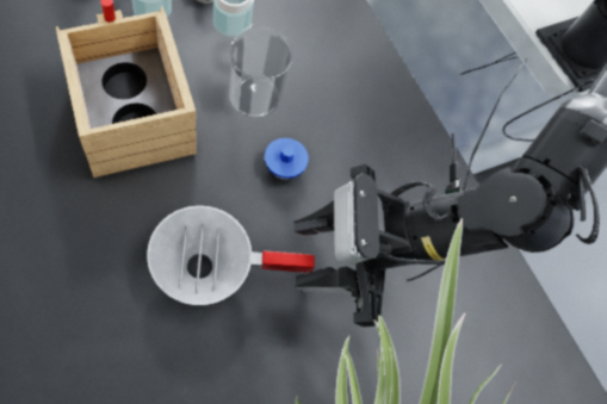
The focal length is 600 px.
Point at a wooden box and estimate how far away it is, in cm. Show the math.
Position in the image: (125, 86)
Opposite edges: (113, 21), (146, 165)
Span in the image = √((146 − 113)² + (165 − 21)²) = 148 px
Physical span ≈ 17.9 cm
Depth = focal length × physical span / span in the image = 600 × 17.9 / 148 = 72.6 cm
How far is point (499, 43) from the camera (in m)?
1.053
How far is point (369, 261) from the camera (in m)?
0.574
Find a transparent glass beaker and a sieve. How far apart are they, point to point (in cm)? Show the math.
Transparent glass beaker: pixel (249, 50), depth ≈ 76.2 cm
Sieve: pixel (193, 240), depth ≈ 69.5 cm
Offset in the image plane ≈ 24.3 cm
Depth offset = 76.2 − 69.5 = 6.7 cm
Distance = √(offset in the image plane² + depth offset²) = √(24.3² + 6.7²) = 25.2 cm
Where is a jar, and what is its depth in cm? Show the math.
Position in the image: (240, 14)
Opposite edges: (213, 8), (252, 8)
Span in the image = 252 − 213 = 39 px
Physical span ≈ 5.3 cm
Depth = focal length × physical span / span in the image = 600 × 5.3 / 39 = 81.5 cm
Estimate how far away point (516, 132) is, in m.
1.330
